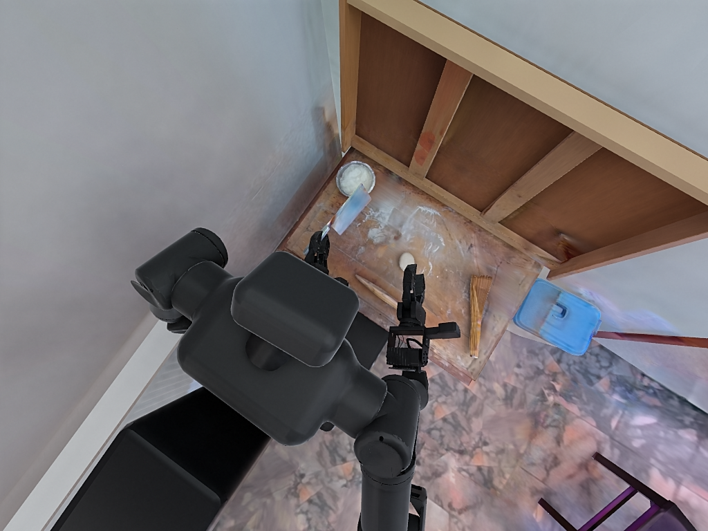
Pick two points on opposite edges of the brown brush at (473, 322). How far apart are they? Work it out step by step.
Physical size: about 28.3 cm
Edges: (469, 352), (482, 275)
Size in pixels = sqrt((482 - 469)^2 + (352 - 275)^2) = 78 px
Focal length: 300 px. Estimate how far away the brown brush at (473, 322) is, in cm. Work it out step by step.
Depth = focal length * physical size / size in pixels = 300 * 28.3 / 78 = 108.8 cm
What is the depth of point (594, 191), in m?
0.757
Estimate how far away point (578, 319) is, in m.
1.299
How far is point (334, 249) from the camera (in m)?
1.189
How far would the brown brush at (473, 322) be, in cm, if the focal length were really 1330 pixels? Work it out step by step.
Depth = focal length * physical size / size in pixels = 1330 * 28.3 / 78 = 482.6 cm
